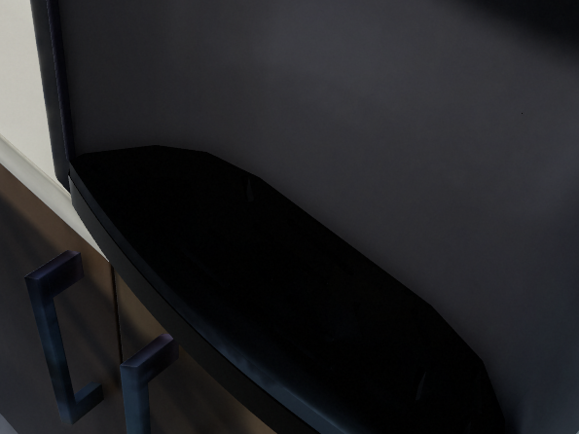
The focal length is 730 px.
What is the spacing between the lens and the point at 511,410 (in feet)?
1.08

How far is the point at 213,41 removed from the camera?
380 mm

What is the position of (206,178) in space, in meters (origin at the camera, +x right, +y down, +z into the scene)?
(-0.047, -0.022, 0.419)

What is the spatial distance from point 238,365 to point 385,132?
0.424 ft

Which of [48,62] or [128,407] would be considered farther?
[128,407]

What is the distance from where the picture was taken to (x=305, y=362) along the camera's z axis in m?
0.34

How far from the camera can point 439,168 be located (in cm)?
32.8

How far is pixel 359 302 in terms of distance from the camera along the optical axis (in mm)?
370

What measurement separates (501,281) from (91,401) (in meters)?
0.47

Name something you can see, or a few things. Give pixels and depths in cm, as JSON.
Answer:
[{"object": "drip tray", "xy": [174, 222], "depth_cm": 39.3}]

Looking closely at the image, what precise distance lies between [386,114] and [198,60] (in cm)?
11.5

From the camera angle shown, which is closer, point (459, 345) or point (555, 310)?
point (555, 310)

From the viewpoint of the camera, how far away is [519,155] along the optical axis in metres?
0.29

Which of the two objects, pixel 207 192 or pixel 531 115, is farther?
pixel 207 192

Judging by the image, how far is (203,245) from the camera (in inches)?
15.11

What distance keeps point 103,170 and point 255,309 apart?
0.13 metres

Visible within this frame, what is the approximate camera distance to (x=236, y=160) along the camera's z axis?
0.43 m

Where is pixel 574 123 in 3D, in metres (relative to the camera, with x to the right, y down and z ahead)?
(0.102, -0.034, 0.267)
